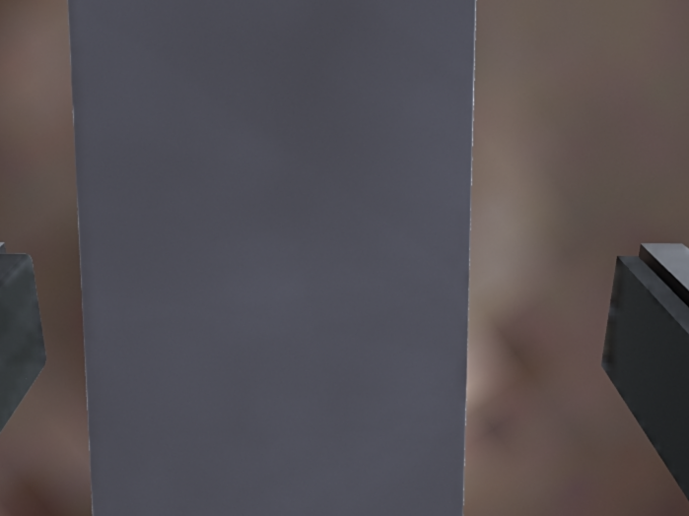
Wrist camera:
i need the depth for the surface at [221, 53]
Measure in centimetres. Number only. 7.6
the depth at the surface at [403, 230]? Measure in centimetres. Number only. 7.8
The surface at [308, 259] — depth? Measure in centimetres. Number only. 7.8
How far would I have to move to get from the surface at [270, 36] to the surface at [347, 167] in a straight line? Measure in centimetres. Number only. 1.4
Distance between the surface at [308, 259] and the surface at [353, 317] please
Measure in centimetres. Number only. 0.7
